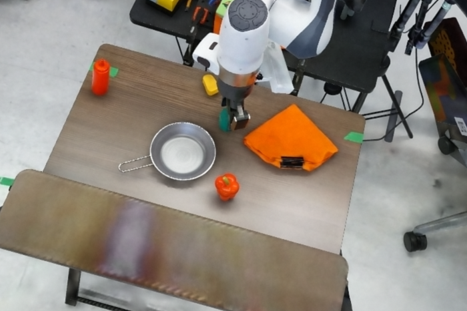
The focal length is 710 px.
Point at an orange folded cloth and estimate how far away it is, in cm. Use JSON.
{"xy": [299, 137], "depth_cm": 153.7}
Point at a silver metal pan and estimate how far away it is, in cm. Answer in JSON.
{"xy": [194, 148], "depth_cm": 150.8}
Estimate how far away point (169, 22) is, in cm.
165.7
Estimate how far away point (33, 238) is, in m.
1.237
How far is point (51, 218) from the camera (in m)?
1.258
